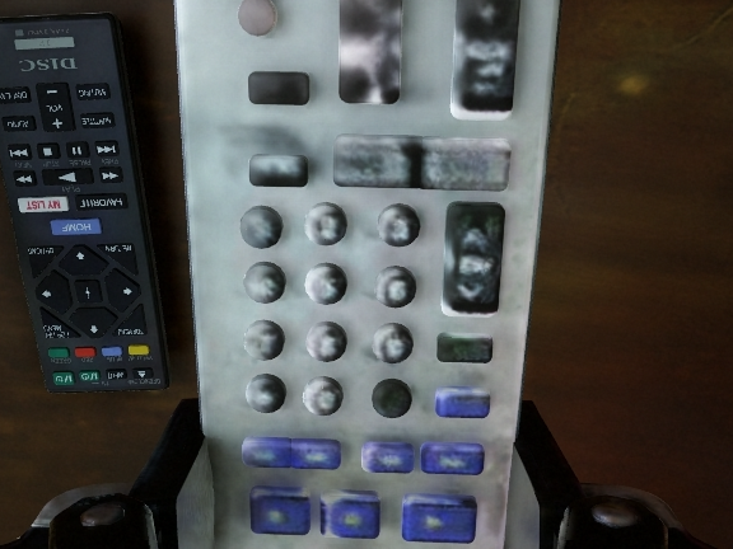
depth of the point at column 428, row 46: 108 mm
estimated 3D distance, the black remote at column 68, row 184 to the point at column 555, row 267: 167 mm
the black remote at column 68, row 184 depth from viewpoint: 271 mm
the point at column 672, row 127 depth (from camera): 279 mm
